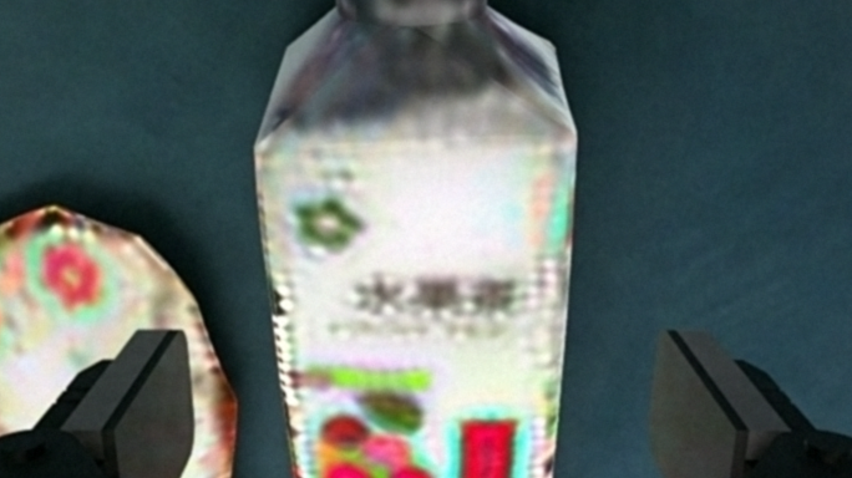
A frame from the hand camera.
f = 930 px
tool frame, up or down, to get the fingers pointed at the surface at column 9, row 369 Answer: Down.
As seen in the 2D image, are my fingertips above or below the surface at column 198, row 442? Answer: Above.
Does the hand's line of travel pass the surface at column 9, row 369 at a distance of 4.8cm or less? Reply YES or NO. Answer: NO.
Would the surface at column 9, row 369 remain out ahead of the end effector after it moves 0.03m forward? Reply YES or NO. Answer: YES.
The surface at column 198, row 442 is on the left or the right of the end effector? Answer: Left.
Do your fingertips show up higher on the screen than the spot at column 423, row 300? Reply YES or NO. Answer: NO.
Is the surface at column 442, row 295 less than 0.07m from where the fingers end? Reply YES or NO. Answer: YES.
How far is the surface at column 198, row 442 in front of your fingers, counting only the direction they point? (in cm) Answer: 7.0cm.
